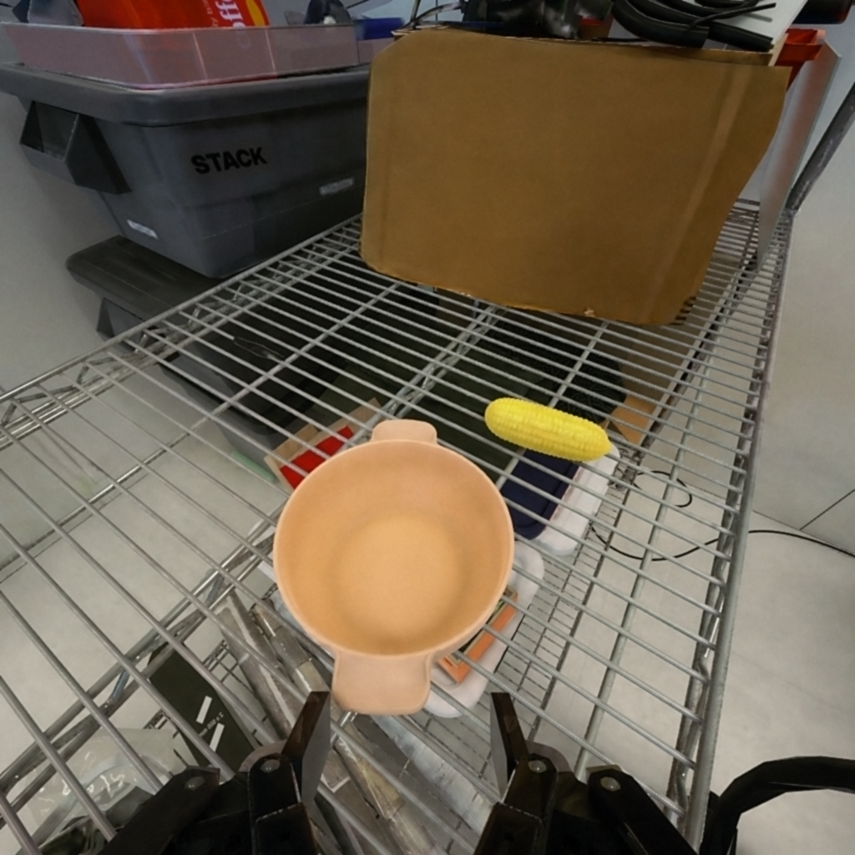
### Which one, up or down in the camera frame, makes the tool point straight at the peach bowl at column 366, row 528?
up

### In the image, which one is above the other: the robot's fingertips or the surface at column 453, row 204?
The surface at column 453, row 204

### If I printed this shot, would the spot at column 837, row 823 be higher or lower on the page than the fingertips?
Lower

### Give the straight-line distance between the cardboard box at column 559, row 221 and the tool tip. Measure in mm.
407

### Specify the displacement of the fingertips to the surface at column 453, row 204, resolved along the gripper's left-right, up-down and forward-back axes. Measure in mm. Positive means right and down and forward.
(34, -363, 239)

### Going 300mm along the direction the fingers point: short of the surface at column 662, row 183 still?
No

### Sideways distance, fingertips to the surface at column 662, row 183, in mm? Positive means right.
204

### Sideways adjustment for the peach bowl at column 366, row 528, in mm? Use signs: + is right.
-32

